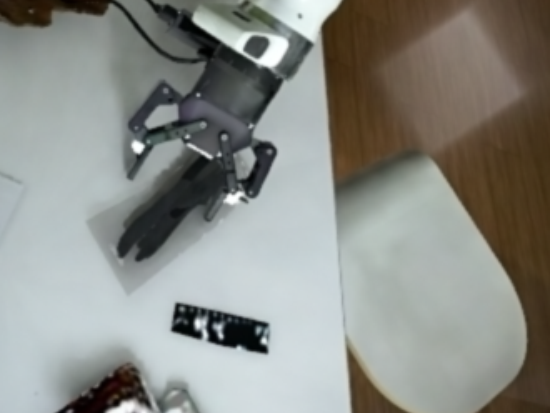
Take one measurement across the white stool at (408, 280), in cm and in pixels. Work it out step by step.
Real span: about 39.2 cm
Edge pixels: (343, 176), (486, 404)
Span in the image = sqrt((486 - 343)^2 + (404 - 176)^2) = 269 px
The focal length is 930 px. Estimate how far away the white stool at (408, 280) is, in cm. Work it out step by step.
Depth = focal length * real span / span in the image = 930 * 39.2 / 269 = 135.5 cm
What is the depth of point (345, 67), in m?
2.388
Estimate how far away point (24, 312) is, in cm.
83.6
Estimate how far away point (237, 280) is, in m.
0.980
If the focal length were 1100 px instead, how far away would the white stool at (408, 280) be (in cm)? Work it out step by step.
Depth = focal length * real span / span in the image = 1100 * 39.2 / 269 = 160.3 cm
